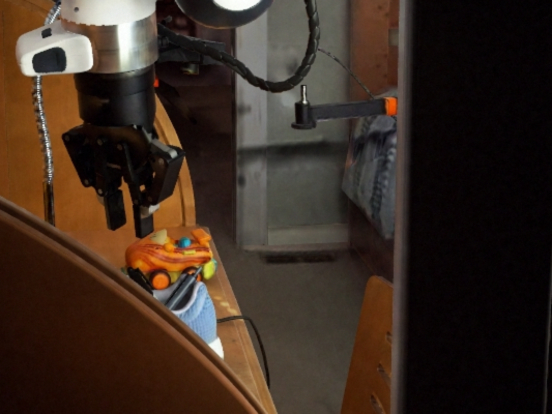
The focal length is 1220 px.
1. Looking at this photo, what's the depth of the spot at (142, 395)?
675 millimeters
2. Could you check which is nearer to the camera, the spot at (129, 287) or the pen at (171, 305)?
the spot at (129, 287)
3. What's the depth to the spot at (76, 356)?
664 millimeters
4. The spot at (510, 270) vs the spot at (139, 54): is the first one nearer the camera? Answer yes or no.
yes
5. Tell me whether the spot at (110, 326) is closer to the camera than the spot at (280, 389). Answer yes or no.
yes
